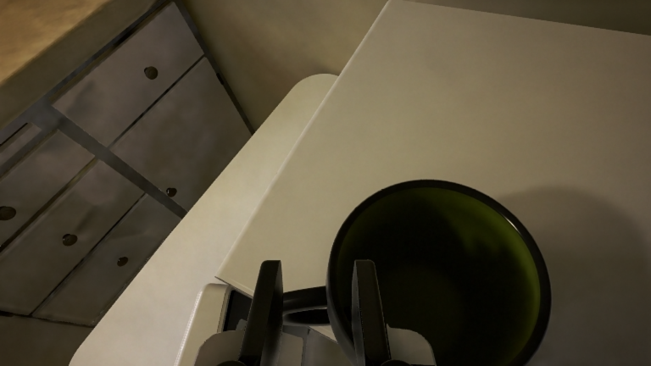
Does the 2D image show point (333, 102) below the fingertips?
no

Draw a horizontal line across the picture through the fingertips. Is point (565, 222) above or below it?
above

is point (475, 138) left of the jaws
no

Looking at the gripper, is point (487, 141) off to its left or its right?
right

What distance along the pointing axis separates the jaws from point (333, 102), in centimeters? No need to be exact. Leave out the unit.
24

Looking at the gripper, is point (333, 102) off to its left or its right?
right

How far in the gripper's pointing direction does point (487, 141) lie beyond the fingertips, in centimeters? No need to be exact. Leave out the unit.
17

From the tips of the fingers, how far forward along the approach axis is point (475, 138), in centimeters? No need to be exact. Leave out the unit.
18

